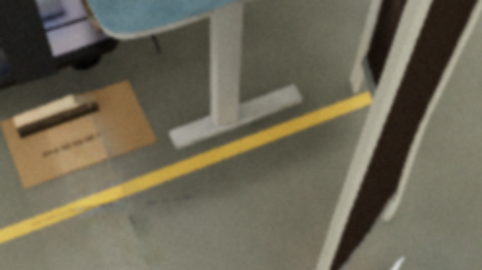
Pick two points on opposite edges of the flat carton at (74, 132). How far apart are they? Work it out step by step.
Actual size: about 47.0 cm
Edge pixels: (11, 155), (141, 109)
Size in pixels = sqrt((141 - 11)^2 + (155 - 109)^2) = 138 px
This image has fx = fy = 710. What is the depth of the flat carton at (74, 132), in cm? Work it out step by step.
Distance from the camera = focal length * actual size / size in pixels = 710 * 47.0 / 138 = 241.8 cm
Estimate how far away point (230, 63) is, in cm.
213.2
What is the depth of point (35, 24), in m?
2.135
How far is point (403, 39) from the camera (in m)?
0.931
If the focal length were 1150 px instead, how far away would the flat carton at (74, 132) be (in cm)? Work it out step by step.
Distance from the camera = focal length * actual size / size in pixels = 1150 * 47.0 / 138 = 391.7 cm
